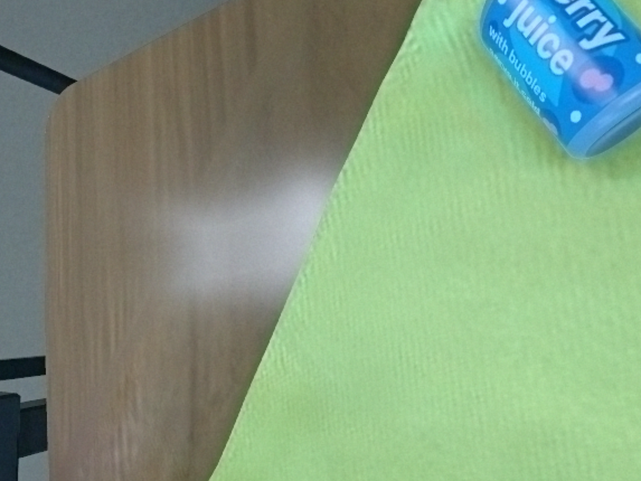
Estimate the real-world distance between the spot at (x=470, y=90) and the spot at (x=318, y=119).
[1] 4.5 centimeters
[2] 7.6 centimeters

1

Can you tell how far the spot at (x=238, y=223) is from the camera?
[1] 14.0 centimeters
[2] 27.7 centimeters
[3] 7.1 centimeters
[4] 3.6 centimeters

1

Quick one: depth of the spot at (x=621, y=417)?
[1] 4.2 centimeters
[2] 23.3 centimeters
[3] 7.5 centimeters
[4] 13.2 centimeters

3

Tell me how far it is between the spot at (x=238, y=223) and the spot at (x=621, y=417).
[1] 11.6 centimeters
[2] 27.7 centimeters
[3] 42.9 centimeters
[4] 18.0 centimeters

1

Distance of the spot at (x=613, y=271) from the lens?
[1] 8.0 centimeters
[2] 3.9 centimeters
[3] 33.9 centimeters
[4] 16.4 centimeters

1

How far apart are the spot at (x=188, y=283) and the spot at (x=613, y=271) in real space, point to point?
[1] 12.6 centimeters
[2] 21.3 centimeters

1

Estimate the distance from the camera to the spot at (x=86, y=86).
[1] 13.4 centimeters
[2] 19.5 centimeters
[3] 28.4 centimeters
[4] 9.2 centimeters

2

